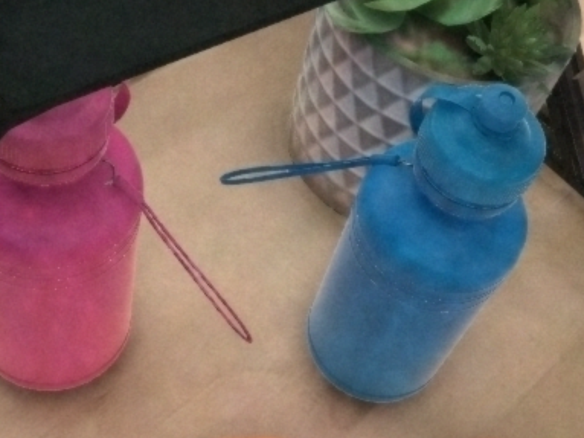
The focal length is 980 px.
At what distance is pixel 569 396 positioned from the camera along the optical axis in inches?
20.10

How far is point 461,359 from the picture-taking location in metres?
0.511

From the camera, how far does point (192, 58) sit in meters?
0.591

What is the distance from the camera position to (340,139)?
506 millimetres

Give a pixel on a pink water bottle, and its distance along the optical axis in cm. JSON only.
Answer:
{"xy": [41, 243], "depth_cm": 35.5}

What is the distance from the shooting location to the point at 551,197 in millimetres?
582

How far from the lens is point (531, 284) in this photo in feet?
1.788

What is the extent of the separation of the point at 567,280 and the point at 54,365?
0.946 feet

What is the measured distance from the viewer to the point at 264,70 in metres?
0.596

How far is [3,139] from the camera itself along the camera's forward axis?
32.3 centimetres

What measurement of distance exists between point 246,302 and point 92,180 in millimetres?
161

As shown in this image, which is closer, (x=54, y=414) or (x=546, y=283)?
(x=54, y=414)

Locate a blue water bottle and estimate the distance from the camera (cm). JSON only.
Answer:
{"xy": [357, 322], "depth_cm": 43.2}

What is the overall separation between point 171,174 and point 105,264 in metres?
0.167

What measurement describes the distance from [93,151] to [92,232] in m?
0.036

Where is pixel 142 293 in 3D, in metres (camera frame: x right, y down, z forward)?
(-0.076, 0.038, 0.500)

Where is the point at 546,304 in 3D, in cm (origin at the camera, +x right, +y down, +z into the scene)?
(14.2, 4.8, 54.0)
